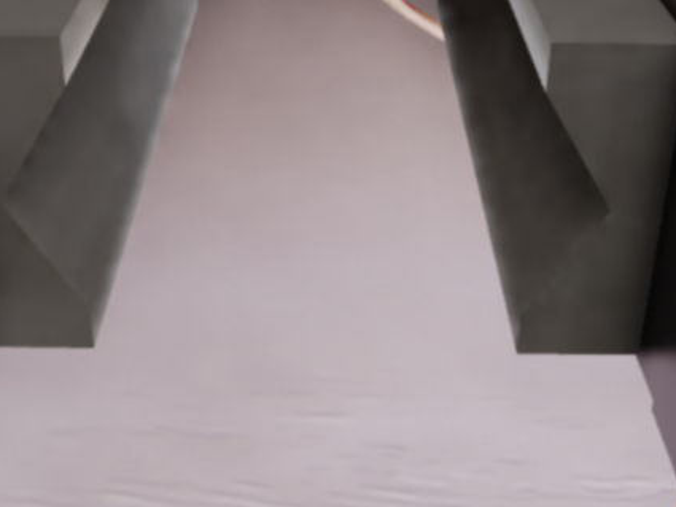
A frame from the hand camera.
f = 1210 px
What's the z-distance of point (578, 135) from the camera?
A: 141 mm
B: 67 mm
B
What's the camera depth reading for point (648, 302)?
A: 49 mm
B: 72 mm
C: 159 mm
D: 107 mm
B
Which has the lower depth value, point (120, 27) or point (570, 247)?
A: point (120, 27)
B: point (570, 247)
B
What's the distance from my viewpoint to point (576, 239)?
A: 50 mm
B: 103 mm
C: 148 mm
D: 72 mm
D
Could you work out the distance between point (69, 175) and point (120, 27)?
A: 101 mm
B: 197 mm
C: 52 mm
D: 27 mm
D
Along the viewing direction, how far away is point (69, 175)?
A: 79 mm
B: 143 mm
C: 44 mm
A
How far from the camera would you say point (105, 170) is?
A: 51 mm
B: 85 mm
B
